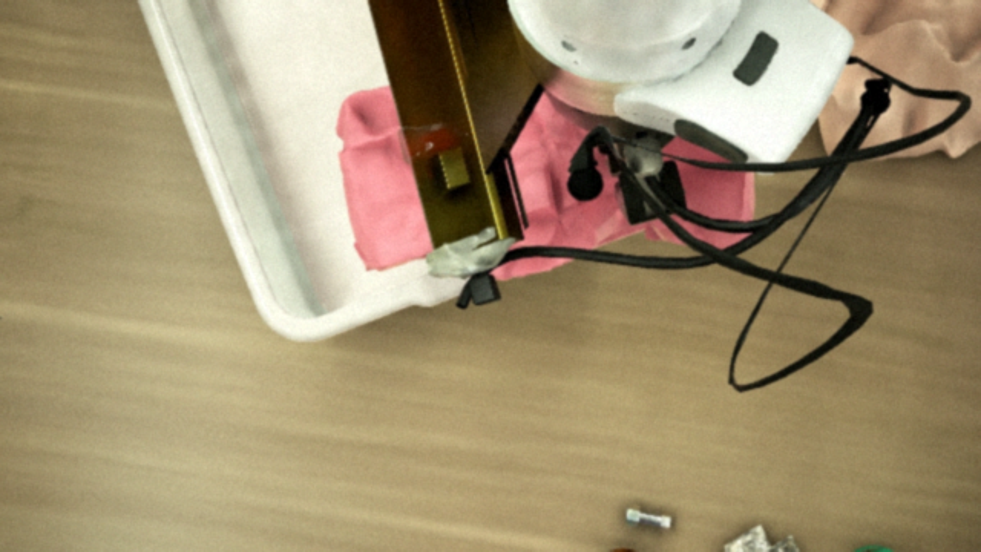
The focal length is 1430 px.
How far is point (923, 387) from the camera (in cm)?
93.9
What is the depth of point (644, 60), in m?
0.507
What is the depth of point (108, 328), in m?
0.984
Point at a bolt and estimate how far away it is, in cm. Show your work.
Location: (656, 519)
Opposite edges: (627, 514), (669, 521)
Span in the image = √((669 - 627)² + (521 - 514)²) = 43 px
Actual span ≈ 2.8 cm
Depth = focal length · actual span / span in the image = 1430 · 2.8 / 43 = 93.1 cm
